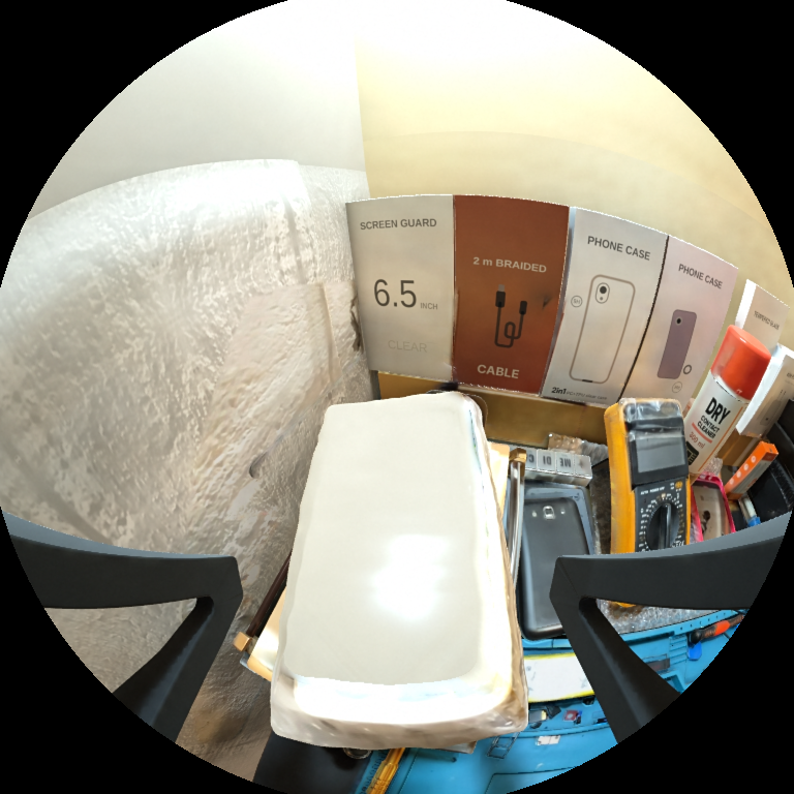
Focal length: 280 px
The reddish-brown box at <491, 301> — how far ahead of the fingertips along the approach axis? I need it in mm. 157
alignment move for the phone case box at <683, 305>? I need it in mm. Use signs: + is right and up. 264, 143
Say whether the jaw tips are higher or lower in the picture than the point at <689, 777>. Higher.
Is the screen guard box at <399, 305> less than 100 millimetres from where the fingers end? No.
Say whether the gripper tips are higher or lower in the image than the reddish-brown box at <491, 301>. Lower.
